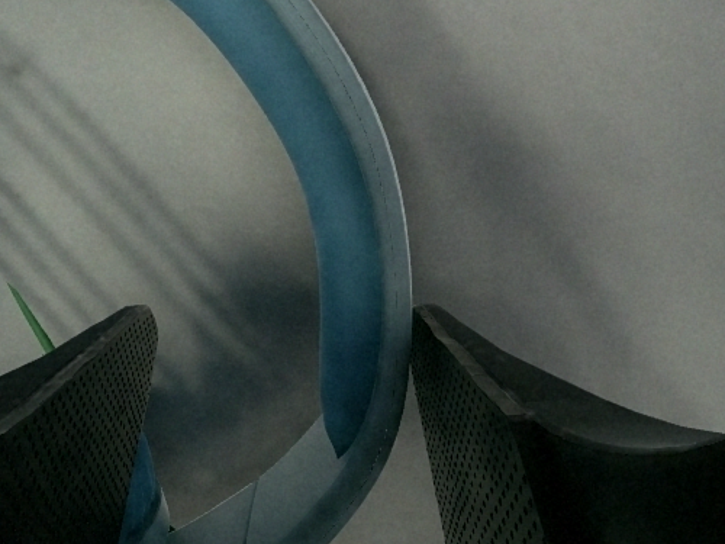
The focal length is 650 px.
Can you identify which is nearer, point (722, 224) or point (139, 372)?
point (139, 372)

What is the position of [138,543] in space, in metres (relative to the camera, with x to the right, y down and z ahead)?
(-0.050, 0.061, 0.145)

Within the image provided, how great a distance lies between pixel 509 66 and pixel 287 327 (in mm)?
90

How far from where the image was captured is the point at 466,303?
0.600 ft

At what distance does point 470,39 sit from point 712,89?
6.0 centimetres

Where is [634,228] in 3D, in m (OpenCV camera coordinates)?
(0.070, -0.012, 0.176)

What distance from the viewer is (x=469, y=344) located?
116 millimetres

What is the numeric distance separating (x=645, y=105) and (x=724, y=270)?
5.0 cm

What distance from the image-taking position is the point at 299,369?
7.44 inches

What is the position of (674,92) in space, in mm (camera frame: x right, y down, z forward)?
(76, -44, 165)

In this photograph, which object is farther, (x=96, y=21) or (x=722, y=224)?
(x=722, y=224)

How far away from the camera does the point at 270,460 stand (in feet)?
0.654

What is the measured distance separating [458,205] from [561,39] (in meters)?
0.047

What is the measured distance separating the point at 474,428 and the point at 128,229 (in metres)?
0.115

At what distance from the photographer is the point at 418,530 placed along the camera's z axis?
0.683 feet

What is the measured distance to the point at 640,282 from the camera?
0.595ft

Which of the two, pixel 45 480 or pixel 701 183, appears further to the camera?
pixel 701 183

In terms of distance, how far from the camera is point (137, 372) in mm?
133

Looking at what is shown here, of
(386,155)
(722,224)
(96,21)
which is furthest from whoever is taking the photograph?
(722,224)

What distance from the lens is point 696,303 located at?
0.603 feet

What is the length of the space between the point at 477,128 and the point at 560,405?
9.5cm

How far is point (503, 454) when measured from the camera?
0.287 feet

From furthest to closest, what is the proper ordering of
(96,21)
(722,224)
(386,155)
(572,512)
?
(722,224), (96,21), (386,155), (572,512)
